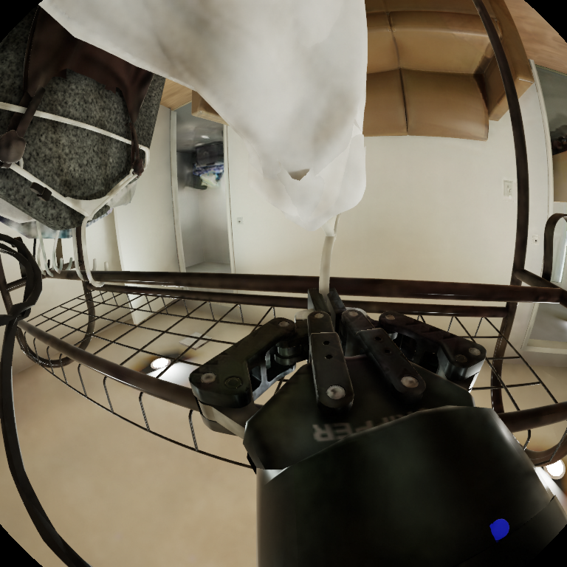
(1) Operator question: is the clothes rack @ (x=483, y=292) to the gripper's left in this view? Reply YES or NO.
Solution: NO.
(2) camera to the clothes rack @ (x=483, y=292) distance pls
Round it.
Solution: 18 cm.
